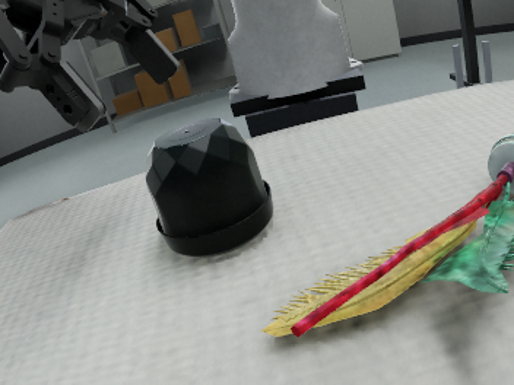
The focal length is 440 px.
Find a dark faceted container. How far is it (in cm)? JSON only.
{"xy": [208, 178], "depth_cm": 25.2}
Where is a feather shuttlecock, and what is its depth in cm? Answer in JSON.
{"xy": [396, 273], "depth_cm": 20.6}
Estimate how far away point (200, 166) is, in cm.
25.0
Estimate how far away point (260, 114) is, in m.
0.53
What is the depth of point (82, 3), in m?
0.24
